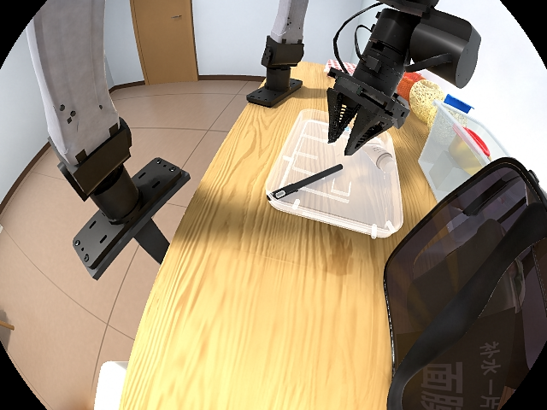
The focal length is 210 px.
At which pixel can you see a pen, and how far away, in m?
[328,172], 0.307 m

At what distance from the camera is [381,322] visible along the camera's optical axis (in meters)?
0.191

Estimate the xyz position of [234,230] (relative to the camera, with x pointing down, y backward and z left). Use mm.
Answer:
(31, -258, 48)

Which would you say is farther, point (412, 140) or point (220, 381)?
point (412, 140)

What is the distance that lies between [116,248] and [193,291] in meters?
0.125

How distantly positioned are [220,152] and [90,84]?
264mm

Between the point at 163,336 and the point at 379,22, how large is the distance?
16.70 inches

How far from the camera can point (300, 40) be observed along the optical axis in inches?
14.24

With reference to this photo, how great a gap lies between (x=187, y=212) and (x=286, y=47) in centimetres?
39.3

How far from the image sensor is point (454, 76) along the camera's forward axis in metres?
0.116

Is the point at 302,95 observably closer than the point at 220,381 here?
No

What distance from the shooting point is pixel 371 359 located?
165 millimetres

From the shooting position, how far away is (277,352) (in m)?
0.174

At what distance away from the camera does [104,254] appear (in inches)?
8.11

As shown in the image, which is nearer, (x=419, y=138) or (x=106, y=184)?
(x=106, y=184)

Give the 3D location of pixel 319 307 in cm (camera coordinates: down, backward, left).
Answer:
(11.0, -20.4, -4.9)

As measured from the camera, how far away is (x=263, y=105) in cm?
45.9

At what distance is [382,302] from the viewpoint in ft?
0.673
